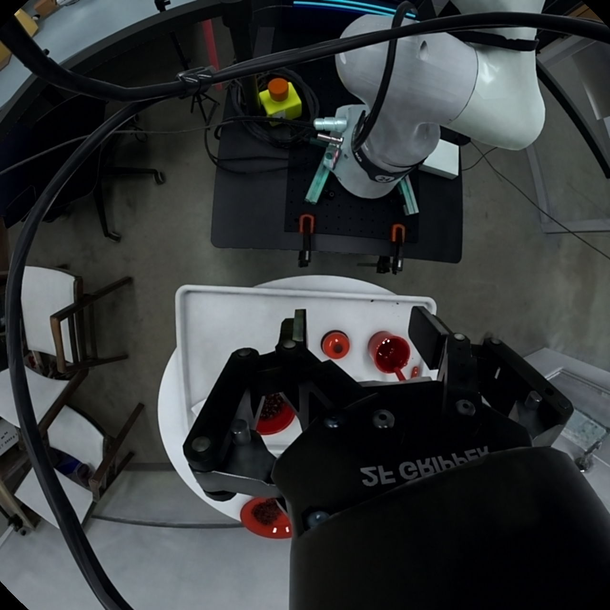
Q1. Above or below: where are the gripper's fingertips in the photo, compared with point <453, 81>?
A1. Below

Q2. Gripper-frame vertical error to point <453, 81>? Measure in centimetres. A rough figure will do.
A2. Up by 19 cm

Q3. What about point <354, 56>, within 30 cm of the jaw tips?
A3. Yes

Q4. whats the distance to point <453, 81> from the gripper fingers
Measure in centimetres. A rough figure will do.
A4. Around 24 cm

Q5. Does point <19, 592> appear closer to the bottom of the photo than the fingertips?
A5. Yes

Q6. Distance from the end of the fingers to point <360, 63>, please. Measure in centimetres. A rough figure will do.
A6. Around 22 cm

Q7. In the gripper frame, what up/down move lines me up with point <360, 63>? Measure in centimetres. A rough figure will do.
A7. Up by 20 cm

